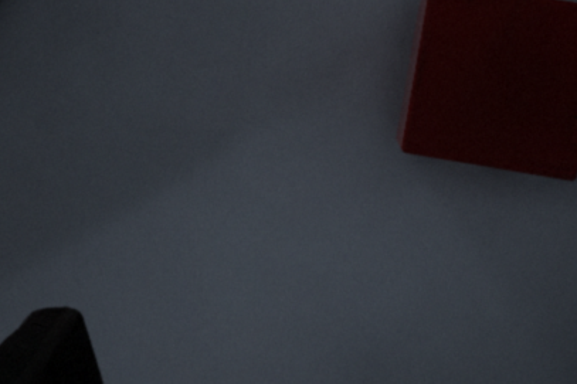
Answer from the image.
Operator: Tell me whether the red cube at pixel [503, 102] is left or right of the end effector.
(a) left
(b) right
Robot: b
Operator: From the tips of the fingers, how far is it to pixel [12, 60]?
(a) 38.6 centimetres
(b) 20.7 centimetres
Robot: b
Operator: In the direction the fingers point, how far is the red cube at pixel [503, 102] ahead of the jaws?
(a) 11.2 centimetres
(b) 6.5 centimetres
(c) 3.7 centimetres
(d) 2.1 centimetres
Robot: a
